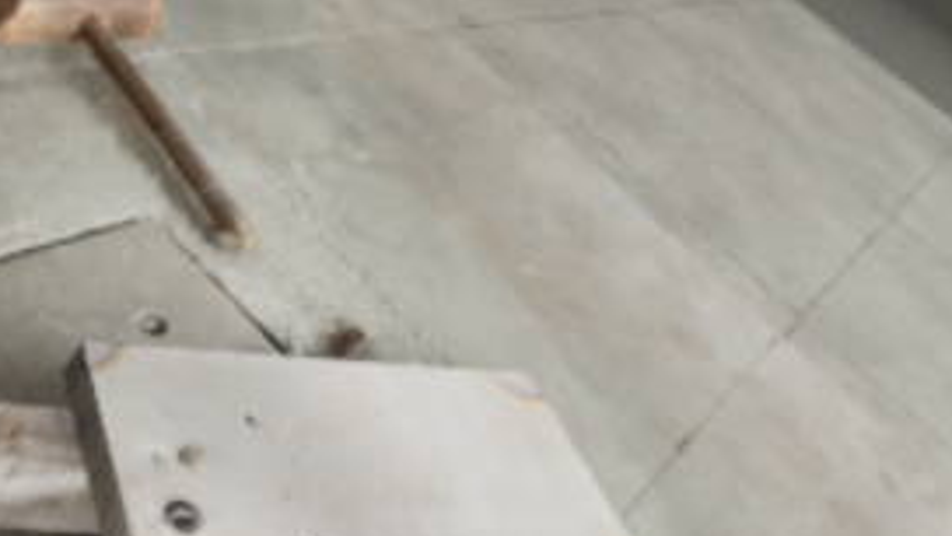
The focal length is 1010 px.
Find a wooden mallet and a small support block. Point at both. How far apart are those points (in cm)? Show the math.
Wooden mallet: pixel (127, 12), depth ~ 88.6 cm
Small support block: pixel (54, 495), depth ~ 52.3 cm
Difference across the image ~ 31.4 cm
Depth difference = 88.6 - 52.3 = 36.3 cm
Straight-line distance = sqrt(difference across the image**2 + depth difference**2) = sqrt(31.4**2 + 36.3**2) = 48.0 cm
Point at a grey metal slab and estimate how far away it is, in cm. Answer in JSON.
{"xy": [292, 478], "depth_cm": 56.7}
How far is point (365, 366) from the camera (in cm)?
68.8
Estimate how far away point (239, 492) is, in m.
0.536
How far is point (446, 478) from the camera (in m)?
0.651
